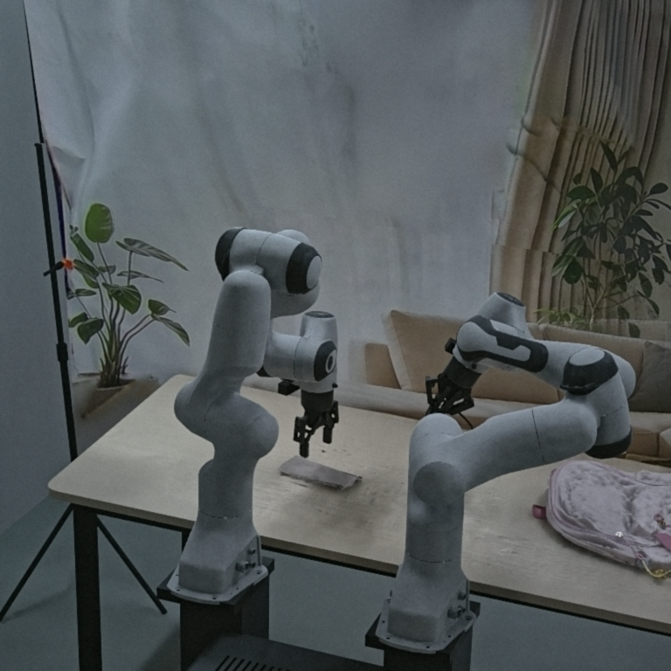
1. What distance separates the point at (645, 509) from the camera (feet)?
Roughly 11.7 feet.
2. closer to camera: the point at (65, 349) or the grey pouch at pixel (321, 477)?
The grey pouch at pixel (321, 477).
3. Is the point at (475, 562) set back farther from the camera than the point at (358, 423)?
No.
